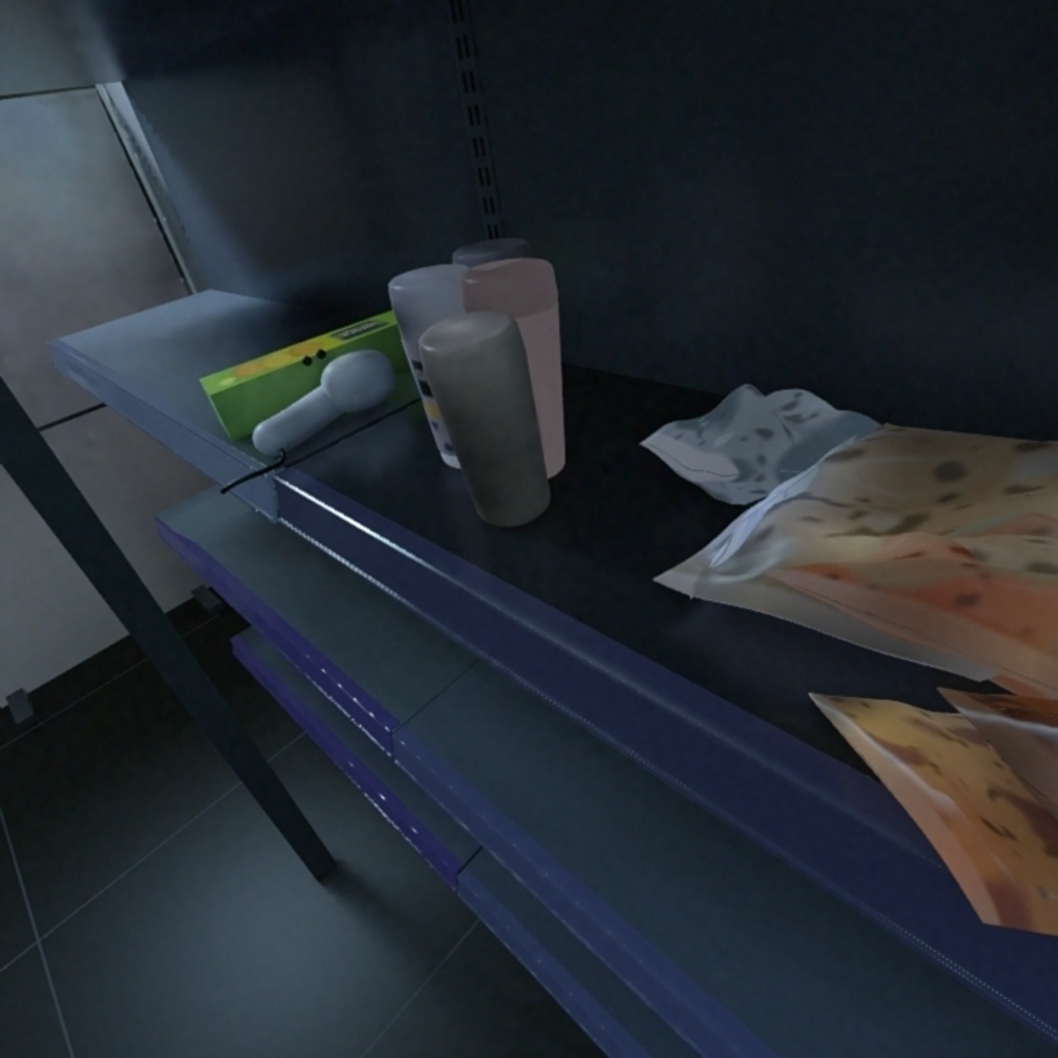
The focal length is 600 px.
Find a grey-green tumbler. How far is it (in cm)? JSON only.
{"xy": [506, 429], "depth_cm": 36.5}
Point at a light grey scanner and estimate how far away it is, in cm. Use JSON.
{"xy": [362, 368], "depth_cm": 58.4}
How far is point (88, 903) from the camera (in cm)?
113.9
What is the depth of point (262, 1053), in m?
0.913
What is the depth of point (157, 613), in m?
0.739
